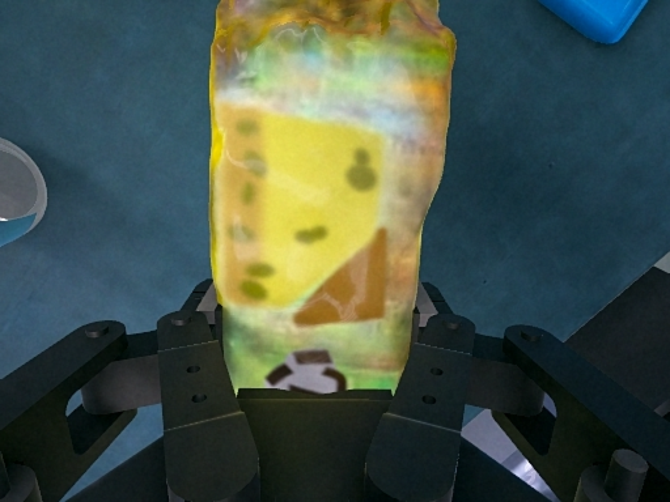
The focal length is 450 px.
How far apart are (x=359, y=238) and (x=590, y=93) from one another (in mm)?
202

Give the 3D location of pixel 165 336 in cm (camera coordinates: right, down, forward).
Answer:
(-4.0, 2.0, 10.5)

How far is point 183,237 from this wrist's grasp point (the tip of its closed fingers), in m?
0.135

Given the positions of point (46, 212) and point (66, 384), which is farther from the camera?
point (46, 212)

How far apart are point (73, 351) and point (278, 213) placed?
0.055 m

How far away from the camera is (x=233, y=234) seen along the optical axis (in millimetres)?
113

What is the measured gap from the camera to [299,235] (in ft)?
0.367

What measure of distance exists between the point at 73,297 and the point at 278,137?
225mm

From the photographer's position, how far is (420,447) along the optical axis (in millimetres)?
63

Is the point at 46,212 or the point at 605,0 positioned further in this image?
the point at 46,212

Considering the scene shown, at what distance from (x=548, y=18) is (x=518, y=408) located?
20.8 centimetres

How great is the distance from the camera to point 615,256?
0.274 metres

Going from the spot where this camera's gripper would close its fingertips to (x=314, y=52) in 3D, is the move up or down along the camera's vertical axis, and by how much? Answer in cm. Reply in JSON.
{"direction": "up", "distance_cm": 6.1}

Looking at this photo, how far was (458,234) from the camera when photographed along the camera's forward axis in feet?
0.871

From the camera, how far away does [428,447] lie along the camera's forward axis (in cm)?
6.4

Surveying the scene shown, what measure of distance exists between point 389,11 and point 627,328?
15.04 inches

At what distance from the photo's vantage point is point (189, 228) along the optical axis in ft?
0.846

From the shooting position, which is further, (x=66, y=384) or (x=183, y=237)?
(x=183, y=237)

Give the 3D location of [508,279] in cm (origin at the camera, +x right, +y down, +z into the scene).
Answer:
(10.8, 1.7, 27.7)

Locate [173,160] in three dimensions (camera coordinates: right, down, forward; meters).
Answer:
(-0.089, -0.050, 0.245)

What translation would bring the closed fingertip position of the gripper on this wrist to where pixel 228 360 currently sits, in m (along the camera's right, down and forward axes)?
(-0.024, 0.015, -0.031)

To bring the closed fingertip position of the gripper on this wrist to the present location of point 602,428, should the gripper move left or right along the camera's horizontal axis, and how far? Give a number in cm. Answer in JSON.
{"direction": "right", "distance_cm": 5.4}

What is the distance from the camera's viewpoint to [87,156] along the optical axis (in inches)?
9.53

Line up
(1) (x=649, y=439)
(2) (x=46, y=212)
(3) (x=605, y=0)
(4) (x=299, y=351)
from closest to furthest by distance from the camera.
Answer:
(1) (x=649, y=439) → (4) (x=299, y=351) → (3) (x=605, y=0) → (2) (x=46, y=212)

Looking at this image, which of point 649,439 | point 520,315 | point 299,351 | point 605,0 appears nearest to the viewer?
point 649,439

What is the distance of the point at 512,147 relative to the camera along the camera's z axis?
0.249 m

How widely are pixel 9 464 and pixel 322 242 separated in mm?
75
